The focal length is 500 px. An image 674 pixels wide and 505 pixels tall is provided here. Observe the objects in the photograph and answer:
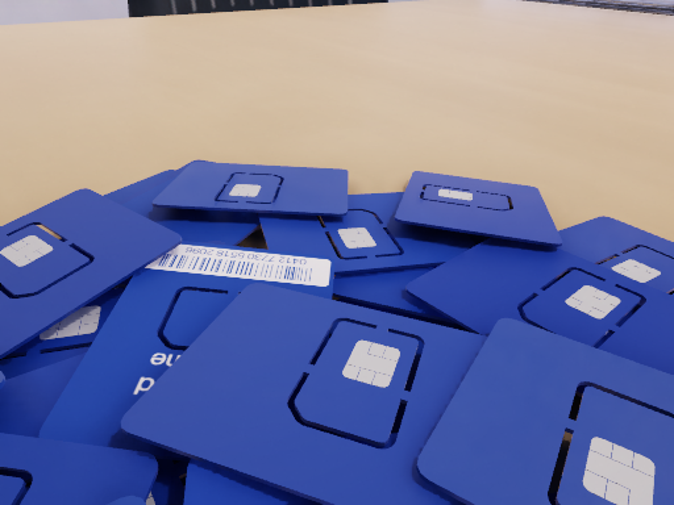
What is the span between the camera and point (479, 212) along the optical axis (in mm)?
145

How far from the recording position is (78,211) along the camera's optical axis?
12.9 cm

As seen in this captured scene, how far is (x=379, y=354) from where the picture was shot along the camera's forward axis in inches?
3.54

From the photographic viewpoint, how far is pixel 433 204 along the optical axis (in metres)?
0.149

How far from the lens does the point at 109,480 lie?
70mm

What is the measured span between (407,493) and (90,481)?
4.4 cm

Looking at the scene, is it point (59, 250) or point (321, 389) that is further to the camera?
point (59, 250)

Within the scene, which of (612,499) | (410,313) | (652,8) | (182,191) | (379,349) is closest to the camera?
(612,499)

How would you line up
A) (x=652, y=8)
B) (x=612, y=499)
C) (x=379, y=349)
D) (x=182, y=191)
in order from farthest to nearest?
1. (x=652, y=8)
2. (x=182, y=191)
3. (x=379, y=349)
4. (x=612, y=499)

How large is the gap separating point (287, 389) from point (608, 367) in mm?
56

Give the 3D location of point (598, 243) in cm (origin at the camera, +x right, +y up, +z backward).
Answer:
(7.2, 0.2, -13.9)

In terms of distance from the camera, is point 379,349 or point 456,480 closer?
point 456,480

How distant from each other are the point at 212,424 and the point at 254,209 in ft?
0.249

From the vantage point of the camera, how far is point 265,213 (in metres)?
0.144

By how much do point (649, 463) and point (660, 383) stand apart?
2.0 centimetres

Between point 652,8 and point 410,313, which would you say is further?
point 652,8

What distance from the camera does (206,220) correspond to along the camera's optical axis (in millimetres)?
144

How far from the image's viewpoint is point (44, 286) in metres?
0.106

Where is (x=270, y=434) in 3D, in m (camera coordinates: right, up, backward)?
(-0.010, -0.027, -0.073)

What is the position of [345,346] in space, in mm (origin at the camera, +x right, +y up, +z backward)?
(2, -17, -91)

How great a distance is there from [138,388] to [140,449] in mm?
12

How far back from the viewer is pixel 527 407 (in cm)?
7.8
